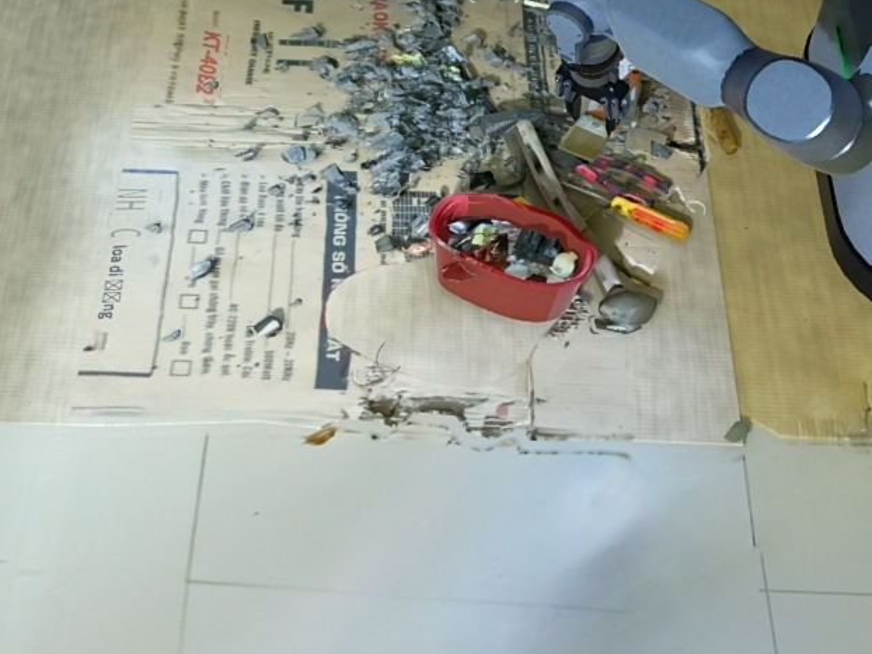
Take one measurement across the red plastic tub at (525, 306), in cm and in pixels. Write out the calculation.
Real size: about 19.7 cm
Opposite edges: (429, 231), (581, 282)
Apparent size = sqrt((581 - 429)^2 + (282 - 231)^2) = 160 px
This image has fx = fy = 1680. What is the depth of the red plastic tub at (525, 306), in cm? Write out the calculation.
Distance = focal length * real size / apparent size = 1680 * 19.7 / 160 = 206.8 cm
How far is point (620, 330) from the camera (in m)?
2.091
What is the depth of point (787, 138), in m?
1.637
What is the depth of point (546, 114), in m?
2.338
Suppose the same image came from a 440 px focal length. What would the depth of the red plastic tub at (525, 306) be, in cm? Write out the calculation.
Distance = focal length * real size / apparent size = 440 * 19.7 / 160 = 54.2 cm
